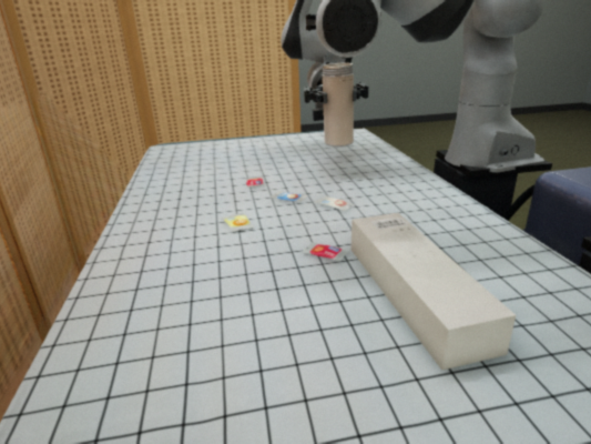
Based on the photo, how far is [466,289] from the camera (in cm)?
45.7

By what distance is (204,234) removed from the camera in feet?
2.371

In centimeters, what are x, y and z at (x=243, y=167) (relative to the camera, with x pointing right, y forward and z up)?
(-13.3, 106.0, 14.1)

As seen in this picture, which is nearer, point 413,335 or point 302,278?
point 413,335

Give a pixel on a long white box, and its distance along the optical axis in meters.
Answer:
(437,303), 0.436 meters

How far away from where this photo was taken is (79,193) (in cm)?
147.8

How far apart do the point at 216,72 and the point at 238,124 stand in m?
0.238

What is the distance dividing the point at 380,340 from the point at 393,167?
62.6cm

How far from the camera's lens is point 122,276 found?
24.01 inches

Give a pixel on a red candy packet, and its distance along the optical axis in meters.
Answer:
(321, 251), 0.637 meters

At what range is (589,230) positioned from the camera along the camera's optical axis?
75.0 centimetres

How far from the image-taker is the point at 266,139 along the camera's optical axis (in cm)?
130.8

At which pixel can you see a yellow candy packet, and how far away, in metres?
(244, 222), 0.746 metres

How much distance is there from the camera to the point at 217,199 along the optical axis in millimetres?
869

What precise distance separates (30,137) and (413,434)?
4.212 feet

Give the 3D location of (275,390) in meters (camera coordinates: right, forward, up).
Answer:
(-0.020, 0.409, -0.166)

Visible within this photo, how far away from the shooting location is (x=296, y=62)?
71.78 inches

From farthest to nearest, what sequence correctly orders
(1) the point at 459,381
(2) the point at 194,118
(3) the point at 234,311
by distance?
(2) the point at 194,118, (3) the point at 234,311, (1) the point at 459,381

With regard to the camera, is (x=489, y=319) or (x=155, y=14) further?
(x=155, y=14)

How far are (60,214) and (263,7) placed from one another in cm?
112.3
